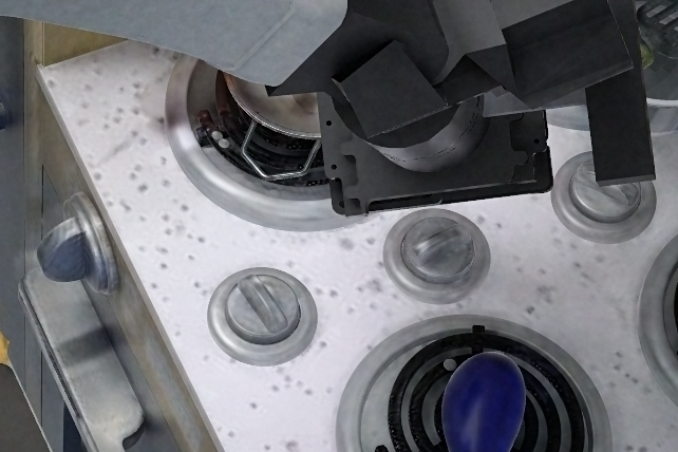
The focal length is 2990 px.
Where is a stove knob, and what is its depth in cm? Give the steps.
Pixel: (270, 322)
Edge pixels: (225, 307), (298, 312)
Size in pixels = √((298 − 225)² + (312 − 307)²) = 73 px
True size ≈ 3.6 cm
Depth = focal length × true size / size in pixels = 2990 × 3.6 / 73 = 147.5 cm
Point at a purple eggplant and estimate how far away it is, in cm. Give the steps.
Pixel: (479, 406)
Edge pixels: (441, 408), (517, 433)
Size in pixels = √((517 − 441)² + (433 − 408)²) = 80 px
True size ≈ 3.8 cm
Depth = focal length × true size / size in pixels = 2990 × 3.8 / 80 = 142.0 cm
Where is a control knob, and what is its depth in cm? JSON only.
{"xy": [59, 258], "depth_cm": 153.4}
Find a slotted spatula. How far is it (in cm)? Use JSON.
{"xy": [657, 38], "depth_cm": 152.4}
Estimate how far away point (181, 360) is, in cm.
145.2
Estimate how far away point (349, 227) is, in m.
1.501
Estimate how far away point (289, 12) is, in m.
1.130
